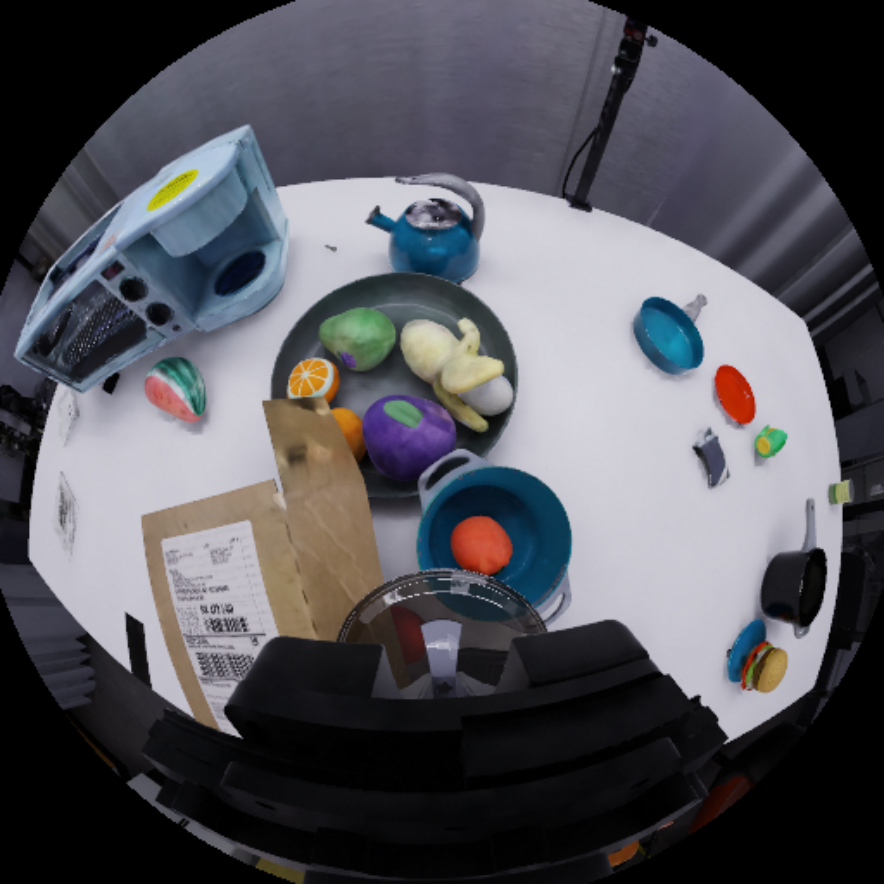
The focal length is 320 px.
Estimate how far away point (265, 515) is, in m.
0.183
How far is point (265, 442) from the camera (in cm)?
31.5
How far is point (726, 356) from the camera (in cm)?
35.5
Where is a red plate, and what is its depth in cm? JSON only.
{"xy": [732, 382], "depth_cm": 34.0}
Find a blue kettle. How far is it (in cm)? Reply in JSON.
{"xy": [449, 249], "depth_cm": 31.7}
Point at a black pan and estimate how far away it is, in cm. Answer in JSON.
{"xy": [782, 565], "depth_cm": 23.7}
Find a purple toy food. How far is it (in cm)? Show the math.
Location: (415, 439)
Edge pixels: (371, 460), (439, 405)
Apparent size = √((439 − 371)² + (460 − 405)²) = 87 px
Actual size ≈ 7.2 cm
Distance = focal length × actual size / apparent size = 320 × 7.2 / 87 = 26.5 cm
